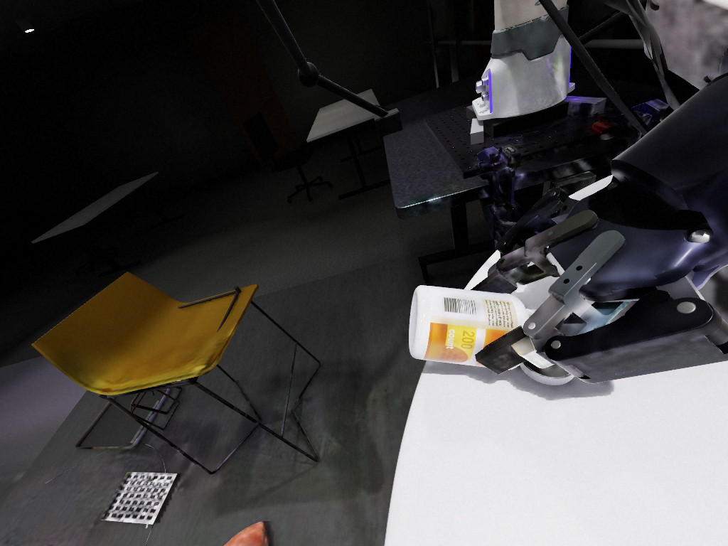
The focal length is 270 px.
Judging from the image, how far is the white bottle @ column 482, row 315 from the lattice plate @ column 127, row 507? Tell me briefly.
About 193.6 cm apart.
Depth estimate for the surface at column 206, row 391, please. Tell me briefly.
About 82.8 cm.
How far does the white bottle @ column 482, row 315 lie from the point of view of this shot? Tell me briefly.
18.3 cm or so.
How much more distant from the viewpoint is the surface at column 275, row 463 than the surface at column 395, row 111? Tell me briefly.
About 39.2 cm further away.
